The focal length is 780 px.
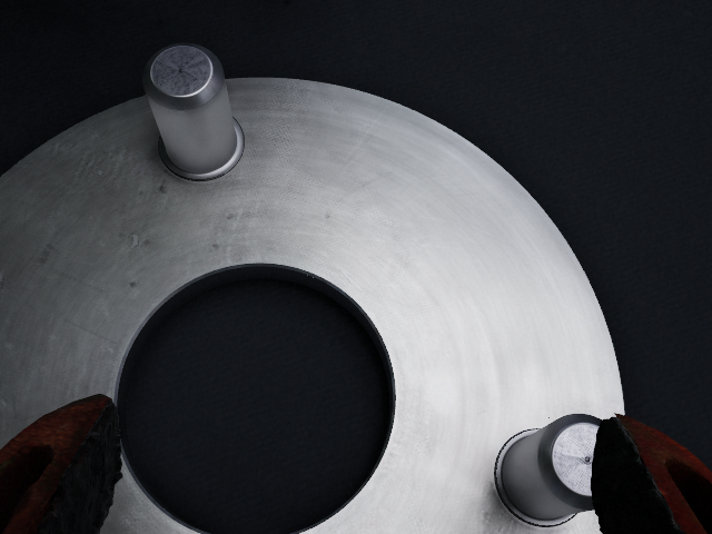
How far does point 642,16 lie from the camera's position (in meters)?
0.19

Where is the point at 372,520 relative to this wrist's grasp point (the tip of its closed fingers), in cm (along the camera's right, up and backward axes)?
(0.3, -1.8, -4.0)

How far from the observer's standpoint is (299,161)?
16.0 centimetres

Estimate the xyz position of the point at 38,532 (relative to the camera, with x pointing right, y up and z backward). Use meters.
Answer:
(-0.028, -0.024, -0.069)

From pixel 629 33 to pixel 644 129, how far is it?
0.03 metres

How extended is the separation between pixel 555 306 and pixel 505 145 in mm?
41

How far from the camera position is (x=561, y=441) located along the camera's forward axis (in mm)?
117

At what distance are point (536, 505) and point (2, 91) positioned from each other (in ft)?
0.46

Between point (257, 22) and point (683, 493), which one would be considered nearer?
point (683, 493)

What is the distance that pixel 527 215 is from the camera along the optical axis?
15.8cm

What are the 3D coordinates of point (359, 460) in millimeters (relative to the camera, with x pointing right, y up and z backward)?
(1, -37, -148)

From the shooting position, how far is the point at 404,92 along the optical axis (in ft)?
0.58

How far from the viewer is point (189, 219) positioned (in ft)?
0.51

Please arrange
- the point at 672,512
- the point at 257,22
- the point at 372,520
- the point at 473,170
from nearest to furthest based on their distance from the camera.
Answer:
the point at 672,512, the point at 372,520, the point at 473,170, the point at 257,22

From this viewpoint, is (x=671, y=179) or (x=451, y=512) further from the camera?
(x=671, y=179)

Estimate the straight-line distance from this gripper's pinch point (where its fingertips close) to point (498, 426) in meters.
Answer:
0.05

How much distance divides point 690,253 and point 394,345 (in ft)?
0.23

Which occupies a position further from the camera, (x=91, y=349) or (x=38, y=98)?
(x=38, y=98)

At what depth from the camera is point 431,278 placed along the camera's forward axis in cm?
15.3

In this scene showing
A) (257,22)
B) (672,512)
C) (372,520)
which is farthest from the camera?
(257,22)

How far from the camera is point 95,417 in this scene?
0.09m

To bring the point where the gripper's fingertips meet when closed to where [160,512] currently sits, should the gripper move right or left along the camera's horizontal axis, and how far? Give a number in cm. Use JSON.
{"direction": "left", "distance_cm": 3.4}

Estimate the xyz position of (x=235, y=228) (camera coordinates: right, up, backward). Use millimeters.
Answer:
(-24, 8, -154)

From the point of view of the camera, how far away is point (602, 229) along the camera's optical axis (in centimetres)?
16.7

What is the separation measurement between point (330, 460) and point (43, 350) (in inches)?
2.24

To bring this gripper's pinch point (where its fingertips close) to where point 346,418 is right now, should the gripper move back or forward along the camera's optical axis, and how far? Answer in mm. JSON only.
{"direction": "forward", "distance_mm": 54}
